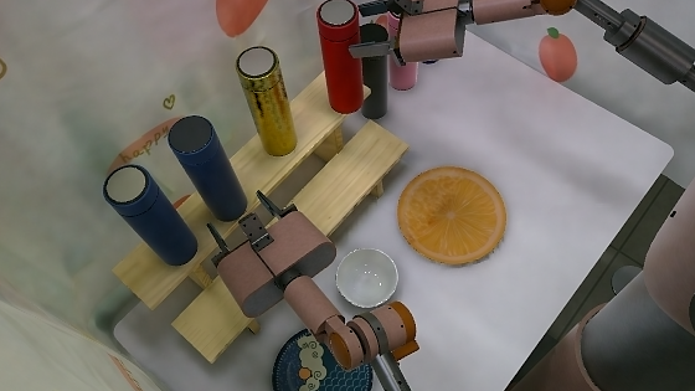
distance camera to the red cylinder at pixel (333, 19)	893 millimeters
distance camera to the red thermos at pixel (349, 71)	977 millimeters
distance camera to the blue thermos at pixel (166, 237)	874 millimeters
distance camera to the orange round plate at pixel (463, 220)	1157 millimeters
distance camera to the blue cylinder at pixel (124, 195)	774 millimeters
distance camera to point (530, 22)	1271 millimeters
point (147, 88) z distance from camera	859 millimeters
